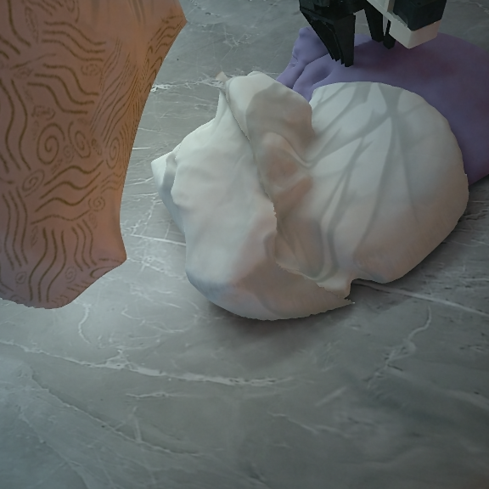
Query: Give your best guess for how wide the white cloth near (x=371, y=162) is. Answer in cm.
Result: 25.2 centimeters
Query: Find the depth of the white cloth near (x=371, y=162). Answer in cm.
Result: 61.5 centimeters
